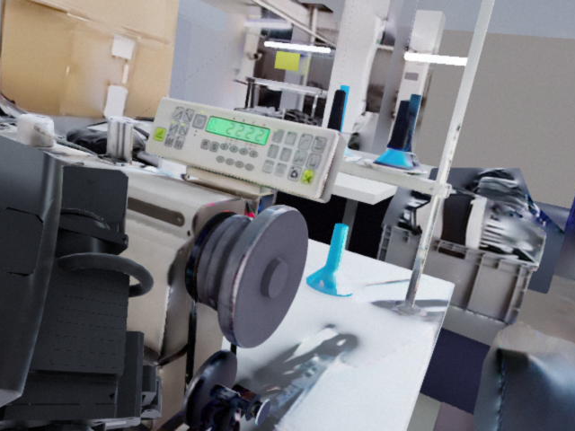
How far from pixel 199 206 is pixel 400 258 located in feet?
5.101

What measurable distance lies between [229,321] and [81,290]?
18.6cm

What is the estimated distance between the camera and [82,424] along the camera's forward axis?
0.535 feet

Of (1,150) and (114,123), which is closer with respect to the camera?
(1,150)

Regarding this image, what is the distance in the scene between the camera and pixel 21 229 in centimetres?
11.9

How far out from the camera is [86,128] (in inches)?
65.58

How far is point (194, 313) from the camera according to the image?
410mm

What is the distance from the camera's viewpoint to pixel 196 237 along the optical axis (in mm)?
389

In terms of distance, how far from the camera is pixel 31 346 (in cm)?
11.5

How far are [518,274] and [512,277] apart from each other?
26mm

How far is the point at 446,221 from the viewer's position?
5.636 ft

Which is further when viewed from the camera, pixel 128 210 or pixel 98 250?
pixel 128 210

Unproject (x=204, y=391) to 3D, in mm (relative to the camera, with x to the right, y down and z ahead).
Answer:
(-78, 166, 395)

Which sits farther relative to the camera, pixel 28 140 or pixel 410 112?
pixel 410 112

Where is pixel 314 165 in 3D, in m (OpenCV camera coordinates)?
(0.026, -0.048, 0.405)

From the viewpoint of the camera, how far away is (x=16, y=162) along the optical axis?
0.130 metres

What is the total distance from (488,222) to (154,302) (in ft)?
5.278
